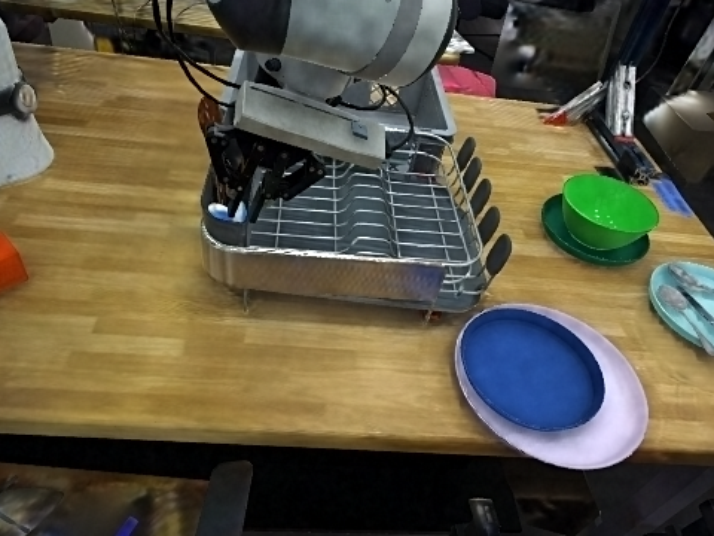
### Estimate the real-world distance between the bright green bowl at (589, 222) and the light purple plate at (619, 411).
[A] 31.0cm
[B] 21.6cm
[A] 31.0cm

### Work out how far the surface at (0, 270) is from the camera's viewpoint.
[A] 135.6cm
[B] 33.2cm
[C] 67.1cm
[C] 67.1cm

### I want to know how far the light purple plate at (619, 411) is from the camera.
[A] 69.0cm
[B] 110.5cm
[A] 69.0cm

### Compute the norm of the vector from the blue plate at (522, 344) to the dish rack at (426, 250).
[A] 19.8cm
[B] 11.9cm
[C] 32.9cm
[A] 19.8cm

